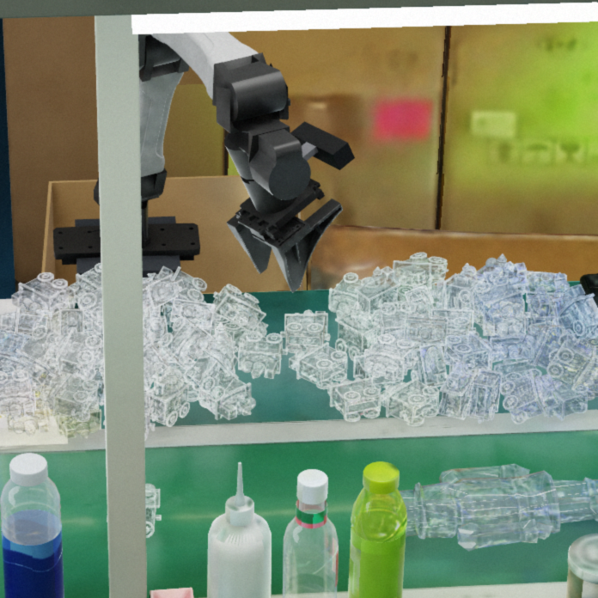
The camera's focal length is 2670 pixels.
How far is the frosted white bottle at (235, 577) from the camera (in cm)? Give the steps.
True span ≈ 7.0 cm
Opposite edges: (207, 577), (271, 577)
Apparent span = 271 - 207 = 64 px
Depth = focal length * true span / apparent span = 2670 * 7.0 / 64 = 292.0 cm
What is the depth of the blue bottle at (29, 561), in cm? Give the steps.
True span ≈ 6.4 cm
Opposite edges: (3, 562), (62, 560)
Apparent span = sqrt((62 - 3)^2 + (562 - 560)^2) = 59 px
Depth = focal length * true span / apparent span = 2670 * 6.4 / 59 = 289.6 cm
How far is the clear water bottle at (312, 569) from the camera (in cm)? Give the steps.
True span ≈ 6.0 cm
Opposite edges: (282, 569), (337, 570)
Apparent span = sqrt((337 - 282)^2 + (570 - 569)^2) = 55 px
Depth = focal length * true span / apparent span = 2670 * 6.0 / 55 = 291.3 cm
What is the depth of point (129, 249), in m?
2.702
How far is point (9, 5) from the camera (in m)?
1.982
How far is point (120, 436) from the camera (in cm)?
282.9
